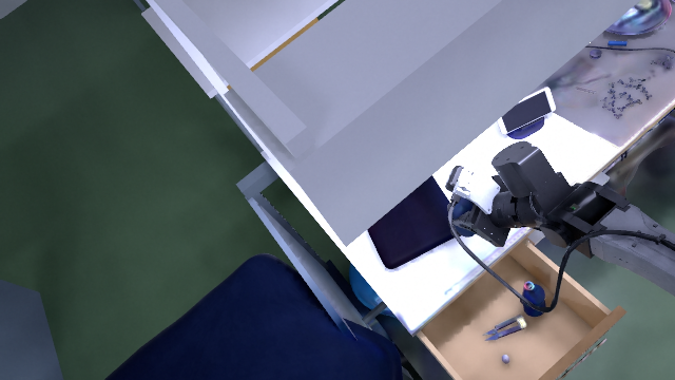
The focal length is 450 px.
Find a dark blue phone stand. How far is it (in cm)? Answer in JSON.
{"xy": [529, 128], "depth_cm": 96.1}
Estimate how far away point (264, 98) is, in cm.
35.3
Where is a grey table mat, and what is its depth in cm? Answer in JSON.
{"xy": [572, 75], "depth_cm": 99.9}
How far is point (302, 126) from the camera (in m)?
0.327
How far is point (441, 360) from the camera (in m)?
0.846
